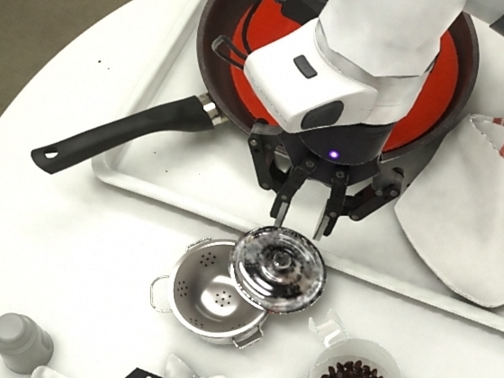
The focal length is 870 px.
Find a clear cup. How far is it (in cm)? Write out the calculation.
Position in the image: (337, 346)
Opposite edges: (309, 375), (402, 375)
Span in the image = 402 − 309 = 93 px
Real span ≈ 8.2 cm
Distance from the camera = focal length × real span / span in the image = 870 × 8.2 / 93 = 76.7 cm
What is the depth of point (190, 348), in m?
0.845
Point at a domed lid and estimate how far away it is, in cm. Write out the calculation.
Position in the image: (274, 253)
Opposite edges: (233, 247), (322, 291)
Span in the image = √((322 − 233)² + (291 − 247)²) = 99 px
Real span ≈ 9.6 cm
Distance from the camera = focal length × real span / span in the image = 870 × 9.6 / 99 = 84.4 cm
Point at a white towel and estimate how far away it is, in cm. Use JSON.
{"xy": [472, 251], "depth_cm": 88.7}
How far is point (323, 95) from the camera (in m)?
0.585
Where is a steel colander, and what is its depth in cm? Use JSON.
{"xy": [198, 303], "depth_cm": 85.2}
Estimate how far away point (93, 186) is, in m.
0.918
